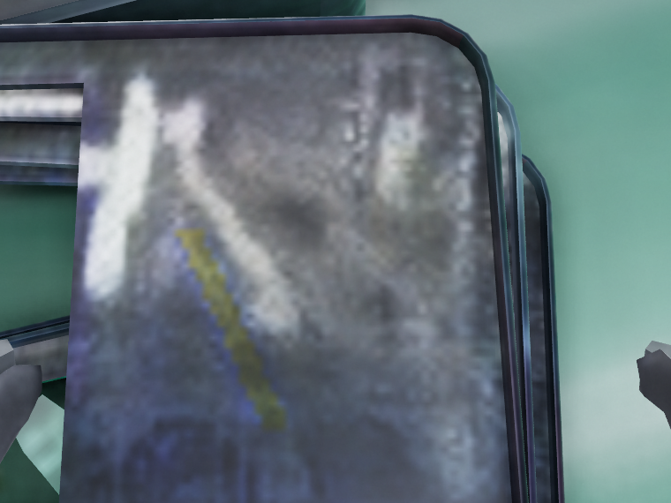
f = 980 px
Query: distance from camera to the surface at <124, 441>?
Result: 11.9 cm
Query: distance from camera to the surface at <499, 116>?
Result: 14.3 cm
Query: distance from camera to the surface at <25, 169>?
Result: 16.1 cm
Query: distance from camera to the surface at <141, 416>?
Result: 12.0 cm
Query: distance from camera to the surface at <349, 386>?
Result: 12.1 cm
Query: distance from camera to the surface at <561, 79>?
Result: 18.6 cm
